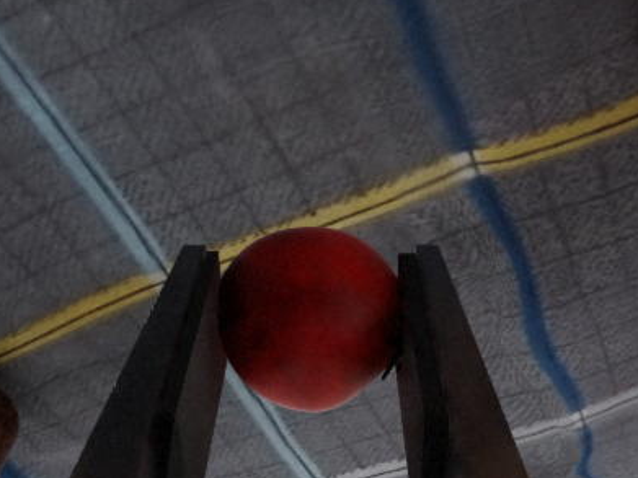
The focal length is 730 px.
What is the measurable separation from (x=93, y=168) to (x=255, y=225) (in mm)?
49

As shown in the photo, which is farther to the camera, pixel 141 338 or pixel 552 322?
pixel 552 322

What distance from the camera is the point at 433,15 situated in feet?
0.59

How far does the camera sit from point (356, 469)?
28.1cm

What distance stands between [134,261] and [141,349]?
0.423 feet

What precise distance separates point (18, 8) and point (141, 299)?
0.10 metres

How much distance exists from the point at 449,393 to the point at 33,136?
6.08 inches

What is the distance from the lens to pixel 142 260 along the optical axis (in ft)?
0.75

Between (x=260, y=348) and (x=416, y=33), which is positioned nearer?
(x=260, y=348)

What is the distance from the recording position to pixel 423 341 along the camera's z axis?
10.6 cm

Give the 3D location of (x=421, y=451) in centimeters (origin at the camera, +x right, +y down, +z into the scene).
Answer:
(1.3, 2.7, 9.7)

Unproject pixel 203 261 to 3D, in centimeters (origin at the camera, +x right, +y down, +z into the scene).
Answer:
(-2.0, 0.4, 12.7)

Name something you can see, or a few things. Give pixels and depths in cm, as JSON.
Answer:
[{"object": "red tomato", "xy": [310, 283], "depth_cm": 11.5}]

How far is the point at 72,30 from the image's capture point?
0.608 feet

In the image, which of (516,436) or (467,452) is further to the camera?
(516,436)

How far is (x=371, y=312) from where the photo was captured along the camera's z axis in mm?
115

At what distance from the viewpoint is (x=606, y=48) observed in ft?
0.59

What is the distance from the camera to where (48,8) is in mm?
183
